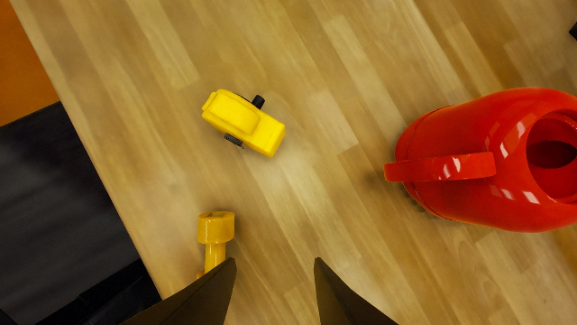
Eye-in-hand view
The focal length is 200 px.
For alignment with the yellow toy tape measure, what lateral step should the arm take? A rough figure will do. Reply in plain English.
About 0.03 m to the left.
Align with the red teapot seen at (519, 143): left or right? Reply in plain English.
Right, judging by the image.
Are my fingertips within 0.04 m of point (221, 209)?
Nope.
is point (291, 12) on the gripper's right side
Yep.
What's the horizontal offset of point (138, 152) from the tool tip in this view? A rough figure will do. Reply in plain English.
My estimate is 0.13 m to the left.
